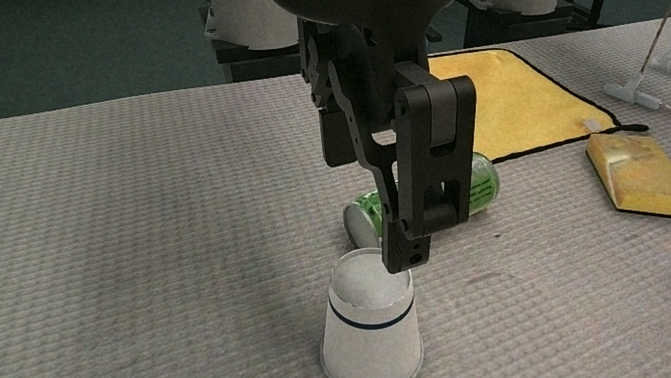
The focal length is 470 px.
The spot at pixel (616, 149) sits 0.479 meters from the camera.
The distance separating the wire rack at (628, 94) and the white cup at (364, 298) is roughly 0.542 meters.
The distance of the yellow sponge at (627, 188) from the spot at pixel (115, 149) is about 0.539 meters.
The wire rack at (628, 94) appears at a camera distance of 0.611 meters.
